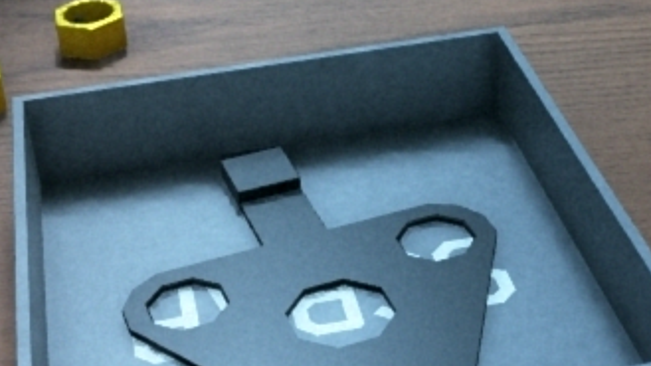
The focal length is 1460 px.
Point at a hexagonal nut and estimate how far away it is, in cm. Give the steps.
Pixel: (80, 28)
Opposite edges: (57, 33), (124, 22)
Apparent size = sqrt((124 - 57)^2 + (33 - 22)^2) = 68 px
Physical size: about 3.0 cm
Distance = focal length * physical size / apparent size = 1460 * 3.0 / 68 = 64.4 cm
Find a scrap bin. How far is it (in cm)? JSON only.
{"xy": [99, 216], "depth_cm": 53.7}
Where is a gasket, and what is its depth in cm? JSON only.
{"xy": [260, 341], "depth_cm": 46.8}
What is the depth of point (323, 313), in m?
0.483
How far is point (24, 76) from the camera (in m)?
0.644
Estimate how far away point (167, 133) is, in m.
0.559
